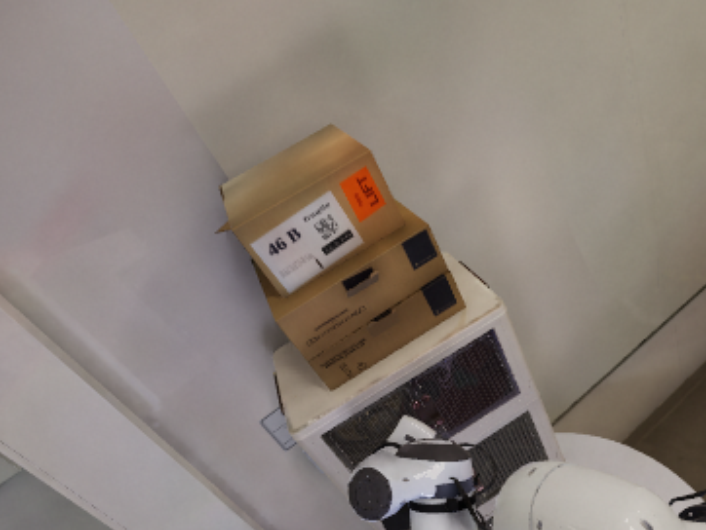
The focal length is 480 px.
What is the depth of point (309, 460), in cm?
132.2
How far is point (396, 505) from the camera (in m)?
0.66
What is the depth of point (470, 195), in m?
1.31
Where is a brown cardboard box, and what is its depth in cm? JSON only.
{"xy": [342, 369], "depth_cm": 91.8}
